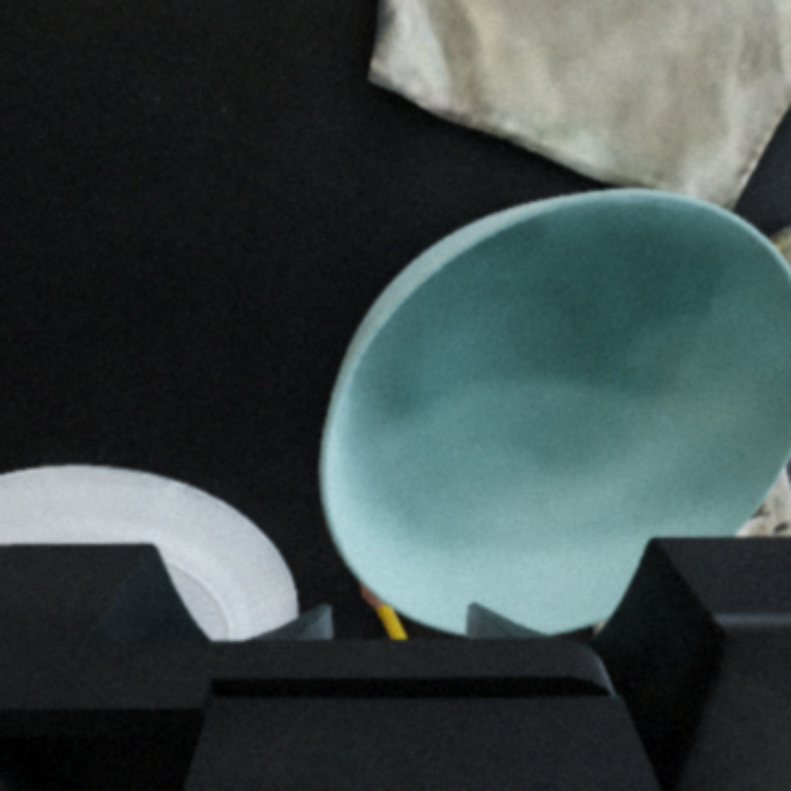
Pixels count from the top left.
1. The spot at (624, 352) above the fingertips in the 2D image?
yes
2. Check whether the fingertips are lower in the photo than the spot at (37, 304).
yes
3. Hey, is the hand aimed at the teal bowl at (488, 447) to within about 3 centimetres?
no
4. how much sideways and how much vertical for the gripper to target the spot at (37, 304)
13.5 centimetres left, 7.1 centimetres up
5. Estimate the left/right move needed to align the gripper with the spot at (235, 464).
7.3 centimetres left
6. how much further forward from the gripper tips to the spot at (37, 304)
approx. 7.6 centimetres
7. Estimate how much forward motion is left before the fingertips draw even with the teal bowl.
approx. 10.2 centimetres
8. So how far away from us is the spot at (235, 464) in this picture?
approx. 23.2 centimetres
